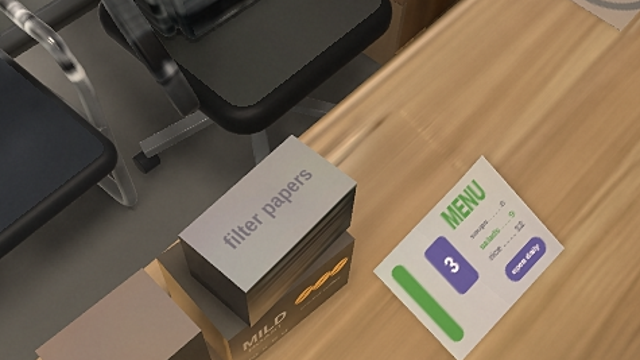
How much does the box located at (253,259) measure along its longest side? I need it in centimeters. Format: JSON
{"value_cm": 14.8}
